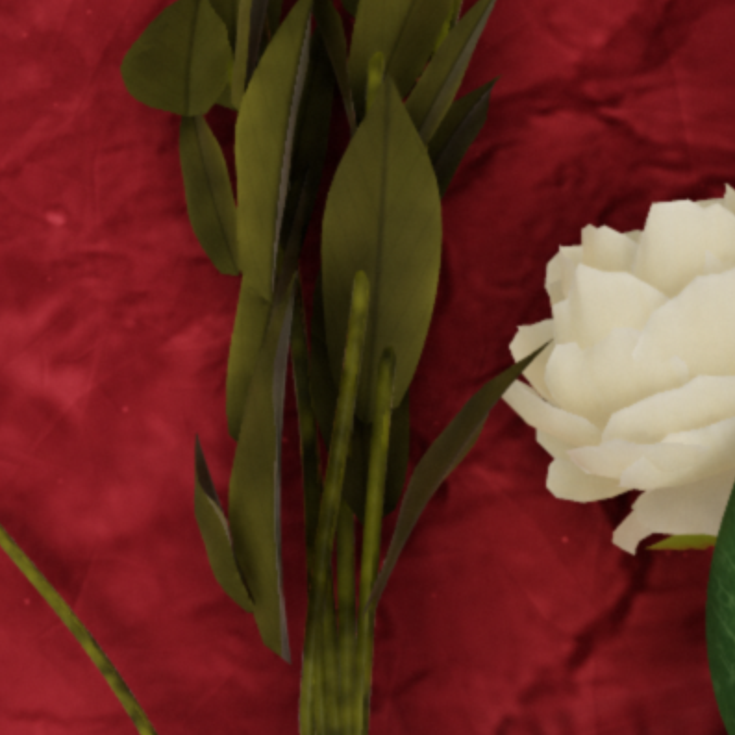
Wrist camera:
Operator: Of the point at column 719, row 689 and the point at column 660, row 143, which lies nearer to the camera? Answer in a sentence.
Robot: Out of the point at column 719, row 689 and the point at column 660, row 143, closest to the camera is the point at column 719, row 689.
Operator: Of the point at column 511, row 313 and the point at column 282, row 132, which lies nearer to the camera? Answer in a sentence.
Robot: Out of the point at column 511, row 313 and the point at column 282, row 132, closest to the camera is the point at column 282, row 132.
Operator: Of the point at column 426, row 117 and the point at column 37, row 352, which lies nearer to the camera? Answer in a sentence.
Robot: Out of the point at column 426, row 117 and the point at column 37, row 352, closest to the camera is the point at column 426, row 117.
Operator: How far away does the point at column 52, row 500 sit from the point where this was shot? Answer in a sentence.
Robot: The z-distance from the camera to the point at column 52, row 500 is 21.1 centimeters.
